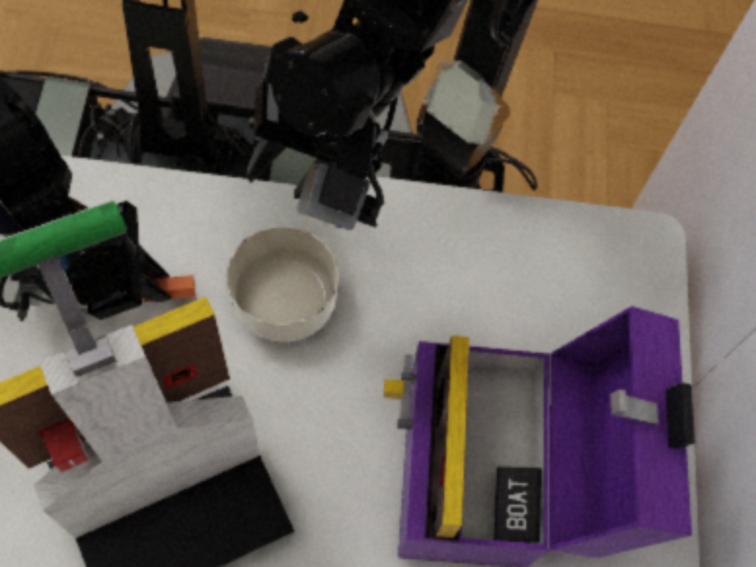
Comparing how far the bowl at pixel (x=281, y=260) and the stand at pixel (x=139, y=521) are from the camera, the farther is the bowl.
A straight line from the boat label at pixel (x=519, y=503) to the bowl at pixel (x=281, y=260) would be 36.4 centimetres long.
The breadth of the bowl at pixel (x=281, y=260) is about 11.3 centimetres.
